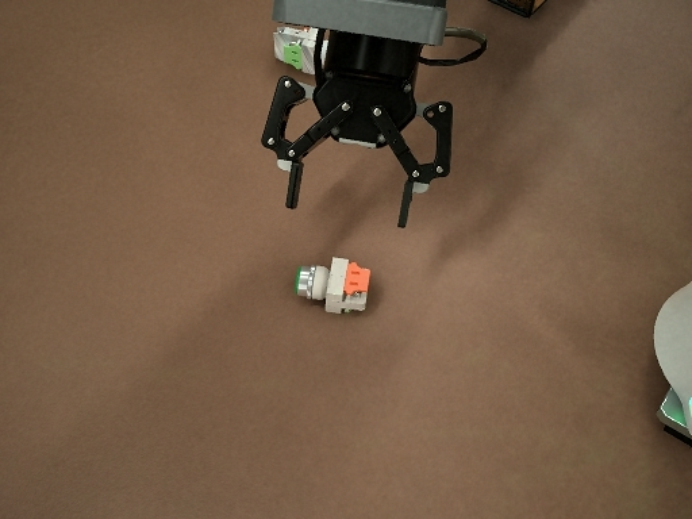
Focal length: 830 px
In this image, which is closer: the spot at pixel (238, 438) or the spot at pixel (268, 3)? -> The spot at pixel (238, 438).
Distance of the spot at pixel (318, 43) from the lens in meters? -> 0.627 m.
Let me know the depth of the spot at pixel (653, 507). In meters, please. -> 0.626 m.
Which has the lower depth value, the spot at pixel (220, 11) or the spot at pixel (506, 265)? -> The spot at pixel (506, 265).
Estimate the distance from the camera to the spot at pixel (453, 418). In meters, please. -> 0.666 m.
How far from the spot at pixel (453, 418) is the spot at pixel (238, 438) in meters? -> 0.172 m.
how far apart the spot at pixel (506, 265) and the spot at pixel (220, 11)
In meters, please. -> 0.456 m.
